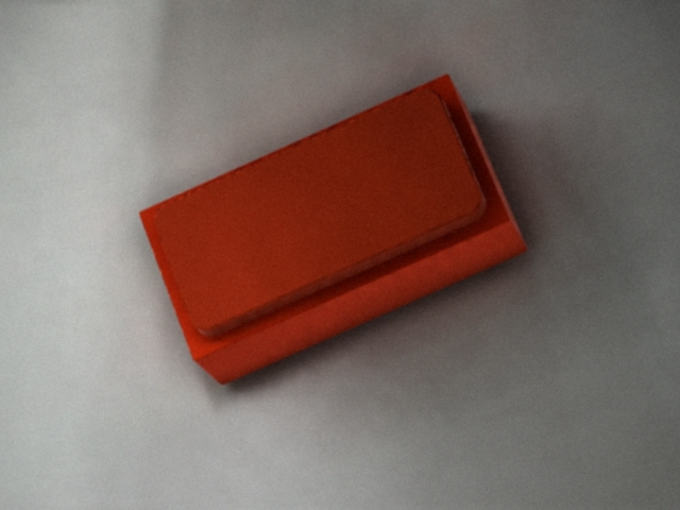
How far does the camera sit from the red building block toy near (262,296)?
20.2 inches from the camera.
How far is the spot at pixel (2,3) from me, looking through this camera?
Roughly 22.5 inches from the viewpoint.
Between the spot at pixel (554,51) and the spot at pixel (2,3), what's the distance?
roughly 4.5 inches
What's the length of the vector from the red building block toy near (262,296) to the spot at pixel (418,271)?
roughly 1.2 inches
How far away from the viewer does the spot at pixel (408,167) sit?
That's 20.2 inches.
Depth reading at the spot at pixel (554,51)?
21.3 inches, roughly.
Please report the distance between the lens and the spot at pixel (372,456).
It's roughly 20.7 inches from the lens.
